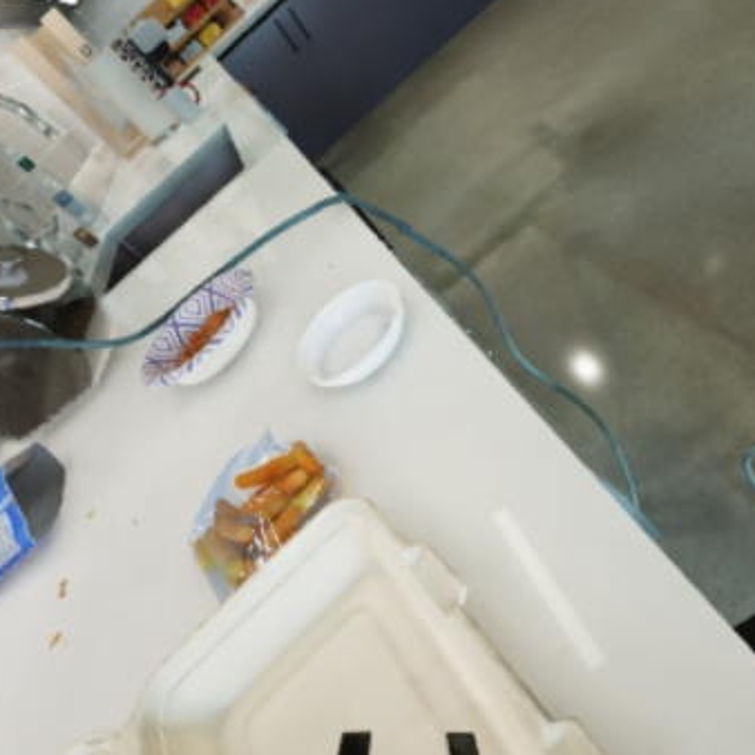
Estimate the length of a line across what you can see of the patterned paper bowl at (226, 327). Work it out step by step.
True size ~ 13.4 cm
Edges: (149, 388), (254, 283)
Apparent size = sqrt((254 - 149)**2 + (388 - 283)**2) = 148 px
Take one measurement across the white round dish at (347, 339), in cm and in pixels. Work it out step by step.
True size ~ 9.1 cm
Edges: (306, 381), (397, 290)
Apparent size = sqrt((397 - 306)**2 + (381 - 290)**2) = 129 px
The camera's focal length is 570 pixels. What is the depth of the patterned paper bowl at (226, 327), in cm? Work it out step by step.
Depth = focal length * true size / apparent size = 570 * 13.4 / 148 = 51.6 cm
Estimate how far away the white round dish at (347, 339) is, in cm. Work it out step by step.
Depth = focal length * true size / apparent size = 570 * 9.1 / 129 = 40.2 cm
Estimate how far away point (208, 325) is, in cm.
56.9
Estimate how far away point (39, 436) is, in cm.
72.9
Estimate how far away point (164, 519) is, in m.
0.426
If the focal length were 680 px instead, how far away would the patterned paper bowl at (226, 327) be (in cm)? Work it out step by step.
Depth = focal length * true size / apparent size = 680 * 13.4 / 148 = 61.6 cm
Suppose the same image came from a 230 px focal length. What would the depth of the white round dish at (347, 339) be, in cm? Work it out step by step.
Depth = focal length * true size / apparent size = 230 * 9.1 / 129 = 16.2 cm
